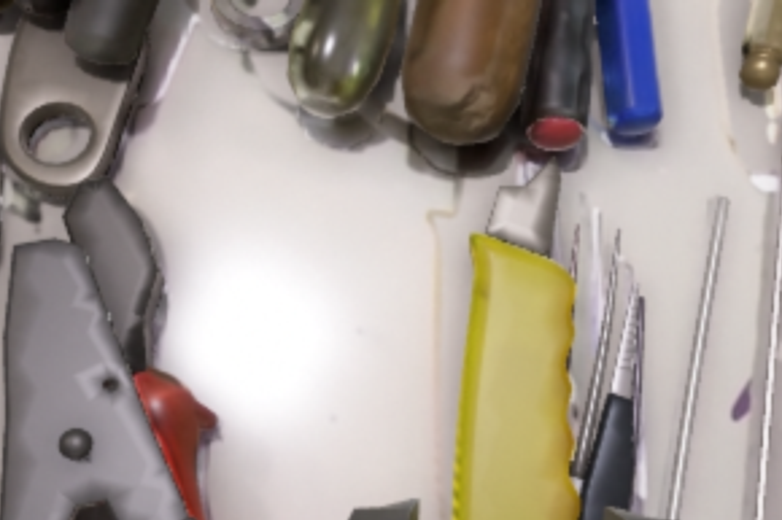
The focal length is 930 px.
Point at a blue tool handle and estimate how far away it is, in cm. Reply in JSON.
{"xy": [640, 74], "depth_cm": 27.2}
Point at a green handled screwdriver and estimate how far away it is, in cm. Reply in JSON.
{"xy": [333, 33], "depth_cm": 25.0}
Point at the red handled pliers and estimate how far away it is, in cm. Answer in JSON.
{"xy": [101, 427], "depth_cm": 22.7}
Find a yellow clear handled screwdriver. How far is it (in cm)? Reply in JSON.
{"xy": [772, 52], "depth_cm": 28.5}
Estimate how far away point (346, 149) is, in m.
0.273
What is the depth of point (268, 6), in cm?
27.9
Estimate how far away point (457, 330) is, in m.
0.266
